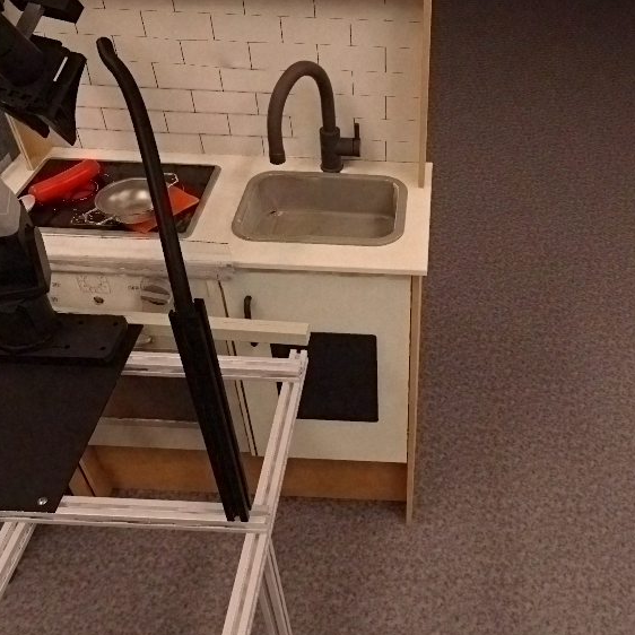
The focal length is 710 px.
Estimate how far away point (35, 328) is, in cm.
77.4
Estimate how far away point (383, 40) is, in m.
1.021
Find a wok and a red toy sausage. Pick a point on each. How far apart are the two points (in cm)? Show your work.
Wok: pixel (124, 208), depth ≈ 101.6 cm
Red toy sausage: pixel (81, 171), depth ≈ 105.4 cm
Offset in the image plane ≈ 10.1 cm
Depth offset = 105.4 − 101.6 = 3.8 cm
Straight-line distance = √(offset in the image plane² + depth offset²) = √(10.1² + 3.8²) = 10.8 cm
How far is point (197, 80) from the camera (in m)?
1.072
